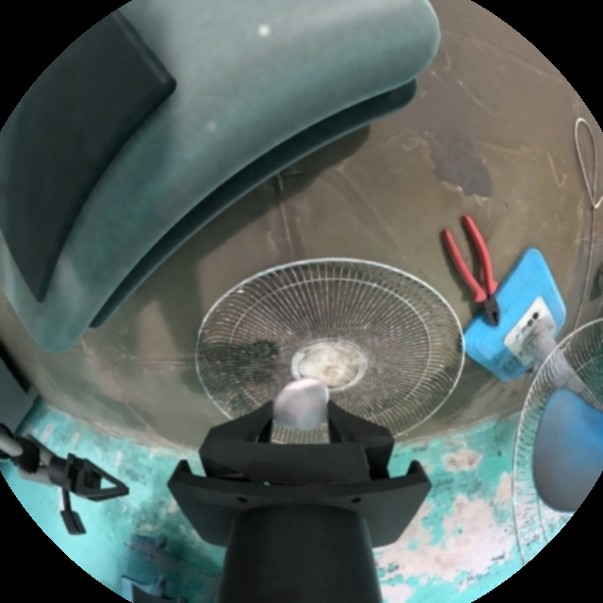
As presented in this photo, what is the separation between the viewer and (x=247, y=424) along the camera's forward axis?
0.106 meters

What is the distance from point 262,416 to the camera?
12.5cm

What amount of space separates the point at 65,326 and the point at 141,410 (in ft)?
1.788

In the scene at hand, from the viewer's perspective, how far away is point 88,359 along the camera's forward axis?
1.477 feet

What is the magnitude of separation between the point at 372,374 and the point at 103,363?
0.635m

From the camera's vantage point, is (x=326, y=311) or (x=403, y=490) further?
(x=326, y=311)

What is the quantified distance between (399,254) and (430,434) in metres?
0.534

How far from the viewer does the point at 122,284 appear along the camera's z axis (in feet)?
0.677

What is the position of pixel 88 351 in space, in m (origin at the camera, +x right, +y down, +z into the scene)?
(-0.554, 0.131, 0.434)

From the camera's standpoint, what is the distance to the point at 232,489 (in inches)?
2.47

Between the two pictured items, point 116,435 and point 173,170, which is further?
point 116,435

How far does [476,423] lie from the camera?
19.86 inches

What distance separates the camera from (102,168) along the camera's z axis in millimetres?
70

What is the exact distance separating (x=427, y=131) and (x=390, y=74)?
19.7 cm

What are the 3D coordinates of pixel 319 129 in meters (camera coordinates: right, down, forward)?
(0.013, -0.123, 0.139)

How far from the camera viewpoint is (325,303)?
329mm

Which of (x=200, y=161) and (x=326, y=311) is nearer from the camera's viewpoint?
(x=200, y=161)
